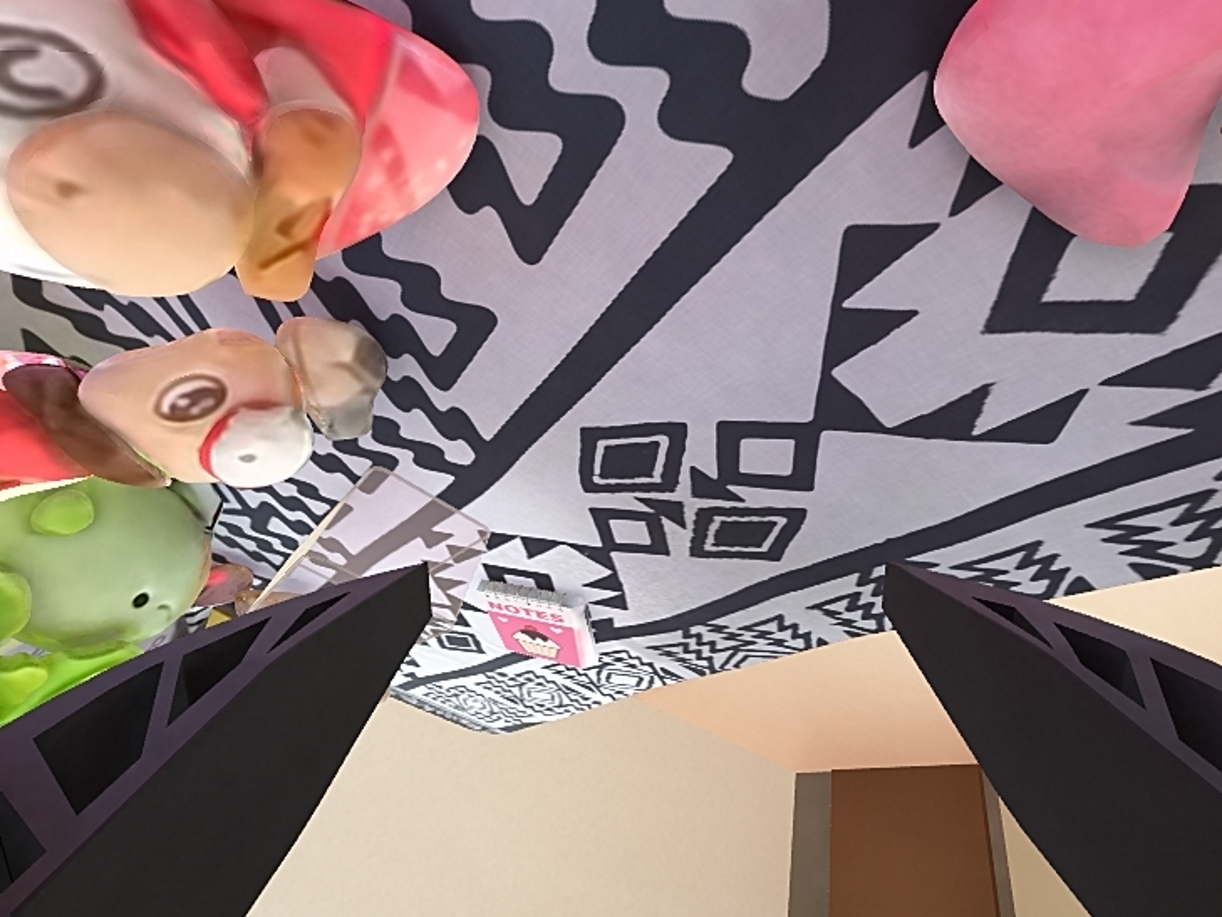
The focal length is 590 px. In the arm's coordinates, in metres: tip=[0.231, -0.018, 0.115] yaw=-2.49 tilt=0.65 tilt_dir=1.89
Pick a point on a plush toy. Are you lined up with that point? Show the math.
Plush toy: at (136, 398)
Where the gripper would land if lowered vertically: (739, 252)
Error right in the image ≈ -0.177 m
Error up in the image ≈ -0.025 m
Image right, in the arm's axes = (cos(yaw), sin(yaw)) = (cos(-2.49), sin(-2.49)) = (-0.795, -0.606)
Image up, in the arm's axes = (-sin(yaw), cos(yaw)) = (0.606, -0.795)
Move = error right · image right + error up · image up = -0.177 · (-0.795, -0.606) + (-0.025) · (0.606, -0.795) = (0.126, 0.127) m
Goal = tip + move = (0.231, -0.018) + (0.126, 0.127) = (0.357, 0.109) m
Distance to move = √(0.126² + 0.127²) = 0.179 m
Lined up (within 0.02 m)? 0.179 ≥ 0.02, so no
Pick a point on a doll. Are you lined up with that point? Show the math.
Doll: at (1061, 72)
Where the gripper would land if lowered vertically: (739, 252)
Error right in the image ≈ 0.056 m
Error up in the image ≈ 0.074 m
Image right, in the arm's axes = (cos(yaw), sin(yaw)) = (cos(-2.49), sin(-2.49)) = (-0.795, -0.606)
Image up, in the arm's axes = (-sin(yaw), cos(yaw)) = (0.606, -0.795)
Move = error right · image right + error up · image up = 0.056 · (-0.795, -0.606) + 0.074 · (0.606, -0.795) = (0.000, -0.093) m
Goal = tip + move = (0.231, -0.018) + (0.000, -0.093) = (0.231, -0.111) m
Distance to move = √(0.000² + (-0.093)²) = 0.093 m
Lined up (within 0.02 m)? 0.093 ≥ 0.02, so no
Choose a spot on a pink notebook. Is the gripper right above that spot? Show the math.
Pink notebook: at (523, 621)
Where the gripper would land if lowered vertically: (739, 252)
Error right in the image ≈ -0.127 m
Error up in the image ≈ -0.358 m
Image right, in the arm's axes = (cos(yaw), sin(yaw)) = (cos(-2.49), sin(-2.49)) = (-0.795, -0.606)
Image up, in the arm's axes = (-sin(yaw), cos(yaw)) = (0.606, -0.795)
Move = error right · image right + error up · image up = -0.127 · (-0.795, -0.606) + (-0.358) · (0.606, -0.795) = (-0.116, 0.362) m
Goal = tip + move = (0.231, -0.018) + (-0.116, 0.362) = (0.115, 0.344) m
Distance to move = √((-0.116)² + 0.362²) = 0.380 m
Lined up (within 0.02 m)? 0.380 ≥ 0.02, so no
